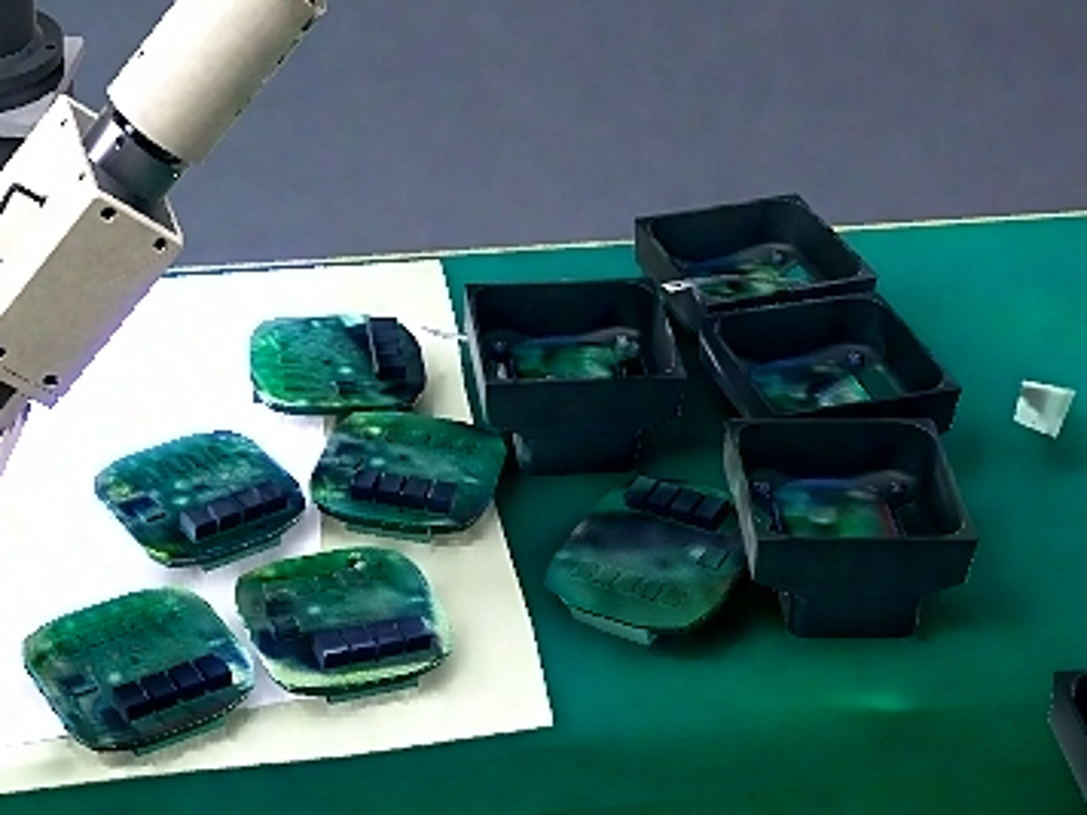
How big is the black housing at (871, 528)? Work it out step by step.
Real span ≈ 9.4 cm
Opposite edges: (742, 528), (974, 528)
Apparent span = 974 - 742 = 232 px
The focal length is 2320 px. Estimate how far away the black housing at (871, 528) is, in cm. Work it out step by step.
Depth = focal length · real span / apparent span = 2320 · 9.4 / 232 = 94.0 cm
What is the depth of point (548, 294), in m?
1.11
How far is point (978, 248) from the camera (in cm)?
125.0
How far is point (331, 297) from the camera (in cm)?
118.9
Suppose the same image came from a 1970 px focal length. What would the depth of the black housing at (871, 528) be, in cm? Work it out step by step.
Depth = focal length · real span / apparent span = 1970 · 9.4 / 232 = 79.8 cm
